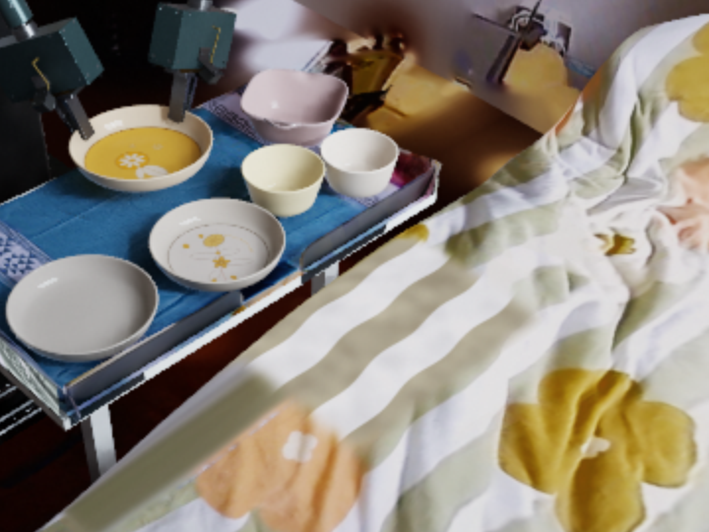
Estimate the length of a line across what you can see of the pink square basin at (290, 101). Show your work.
True size ~ 15.9 cm
Edges: (240, 100), (338, 114)
Apparent size = sqrt((338 - 240)**2 + (114 - 100)**2) = 99 px
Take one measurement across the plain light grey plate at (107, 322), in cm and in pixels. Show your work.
True size ~ 18.7 cm
Edges: (5, 308), (157, 308)
Apparent size = 157 - 5 = 152 px
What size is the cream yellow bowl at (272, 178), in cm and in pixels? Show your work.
True size ~ 11.1 cm
Edges: (244, 180), (322, 180)
Apparent size = 322 - 244 = 78 px
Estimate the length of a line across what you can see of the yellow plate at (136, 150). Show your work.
True size ~ 20.1 cm
Edges: (68, 148), (210, 148)
Apparent size = 210 - 68 = 142 px
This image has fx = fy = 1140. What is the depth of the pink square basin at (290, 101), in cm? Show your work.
Distance = focal length * true size / apparent size = 1140 * 15.9 / 99 = 183.1 cm
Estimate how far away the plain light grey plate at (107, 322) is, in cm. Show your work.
Distance = focal length * true size / apparent size = 1140 * 18.7 / 152 = 140.2 cm
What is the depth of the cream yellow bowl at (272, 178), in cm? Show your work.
Distance = focal length * true size / apparent size = 1140 * 11.1 / 78 = 162.2 cm
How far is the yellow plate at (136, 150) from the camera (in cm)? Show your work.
Distance = focal length * true size / apparent size = 1140 * 20.1 / 142 = 161.4 cm
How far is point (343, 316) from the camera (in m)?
1.71
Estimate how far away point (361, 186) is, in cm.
163.0
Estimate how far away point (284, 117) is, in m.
1.81
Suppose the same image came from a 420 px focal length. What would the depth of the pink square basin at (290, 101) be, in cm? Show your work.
Distance = focal length * true size / apparent size = 420 * 15.9 / 99 = 67.5 cm
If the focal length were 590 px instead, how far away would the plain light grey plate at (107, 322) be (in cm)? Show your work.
Distance = focal length * true size / apparent size = 590 * 18.7 / 152 = 72.6 cm
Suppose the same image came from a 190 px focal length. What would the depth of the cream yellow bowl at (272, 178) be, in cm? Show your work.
Distance = focal length * true size / apparent size = 190 * 11.1 / 78 = 27.0 cm
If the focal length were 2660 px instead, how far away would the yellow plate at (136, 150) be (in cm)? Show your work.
Distance = focal length * true size / apparent size = 2660 * 20.1 / 142 = 376.5 cm
